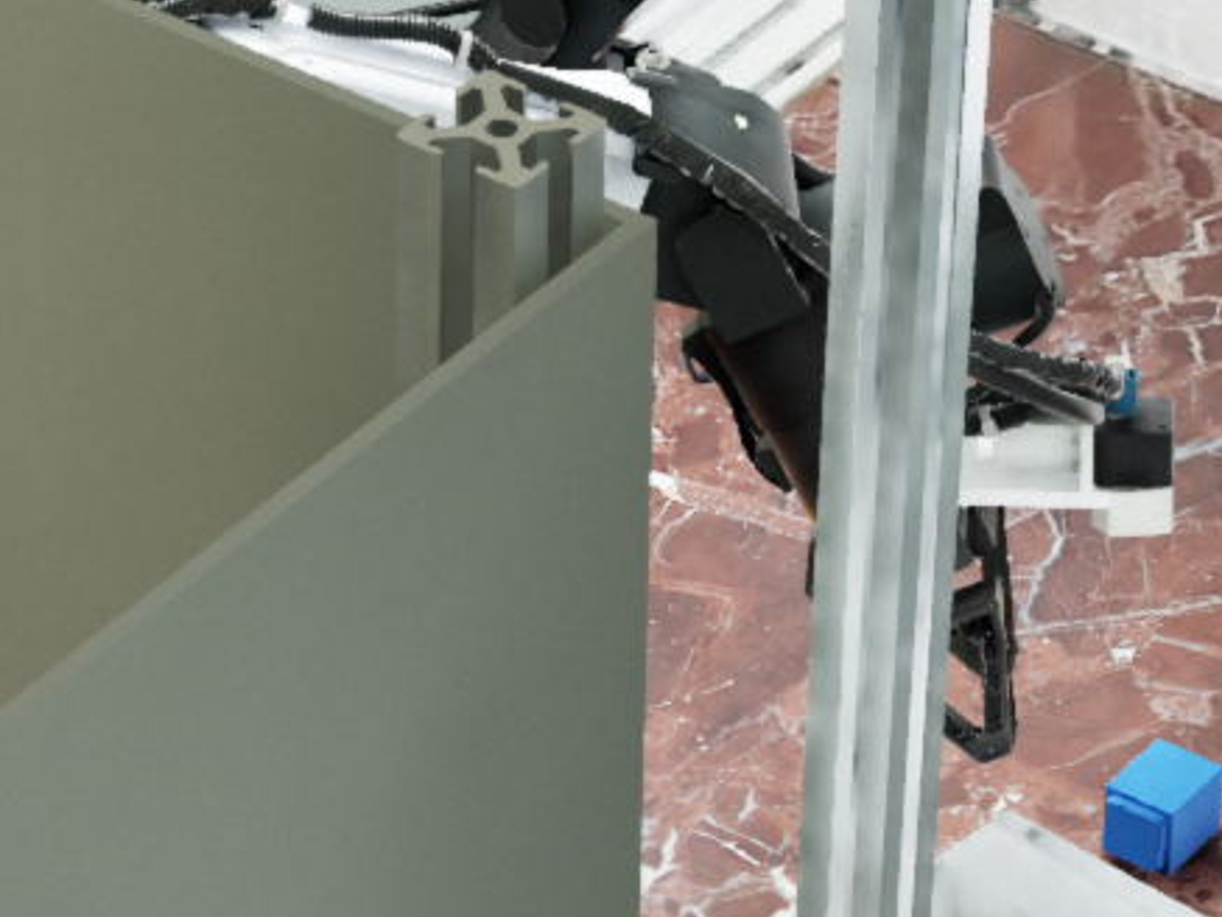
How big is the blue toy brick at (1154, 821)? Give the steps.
Actual size ~ 5.1 cm
Edge pixels: (1136, 866), (1185, 752)
Size in pixels = sqrt((1185 - 1136)**2 + (866 - 752)**2) = 124 px
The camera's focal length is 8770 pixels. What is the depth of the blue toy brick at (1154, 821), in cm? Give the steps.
Distance from the camera = focal length * actual size / size in pixels = 8770 * 5.1 / 124 = 360.7 cm
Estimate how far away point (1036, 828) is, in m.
3.394
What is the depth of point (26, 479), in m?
2.468
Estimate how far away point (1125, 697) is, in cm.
359.2
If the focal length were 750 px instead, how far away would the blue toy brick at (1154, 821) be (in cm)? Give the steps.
Distance from the camera = focal length * actual size / size in pixels = 750 * 5.1 / 124 = 30.8 cm
